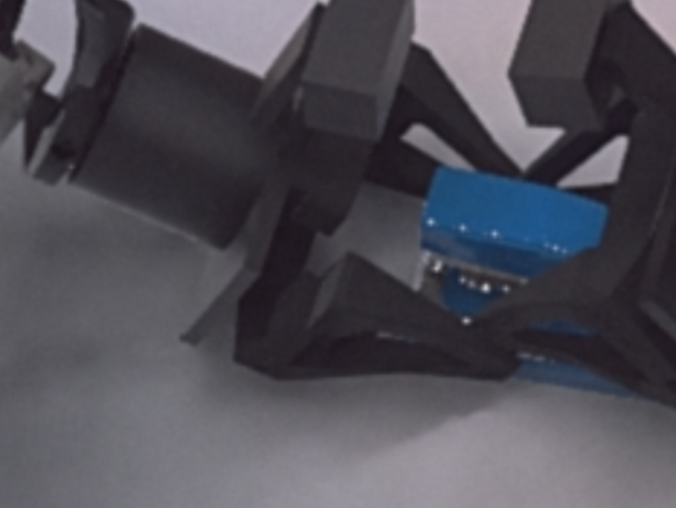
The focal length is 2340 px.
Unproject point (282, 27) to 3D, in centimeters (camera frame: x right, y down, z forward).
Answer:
(-2.0, -8.3, 85.5)

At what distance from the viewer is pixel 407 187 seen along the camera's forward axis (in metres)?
0.80

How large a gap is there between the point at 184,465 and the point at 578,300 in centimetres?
15.8

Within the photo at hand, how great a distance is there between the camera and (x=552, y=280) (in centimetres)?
70.0

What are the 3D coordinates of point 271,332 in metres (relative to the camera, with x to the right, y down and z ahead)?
(-0.021, 0.025, 0.746)

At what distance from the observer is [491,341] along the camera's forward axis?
2.461ft

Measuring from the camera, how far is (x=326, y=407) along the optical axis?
30.41 inches

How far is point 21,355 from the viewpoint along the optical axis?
31.28 inches

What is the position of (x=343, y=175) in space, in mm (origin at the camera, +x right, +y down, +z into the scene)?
(2, -25, 733)

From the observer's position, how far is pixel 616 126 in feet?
2.38

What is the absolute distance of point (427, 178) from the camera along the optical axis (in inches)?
31.46

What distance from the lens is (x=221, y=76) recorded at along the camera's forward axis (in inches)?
29.05

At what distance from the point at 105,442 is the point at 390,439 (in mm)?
94

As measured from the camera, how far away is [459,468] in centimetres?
75.6
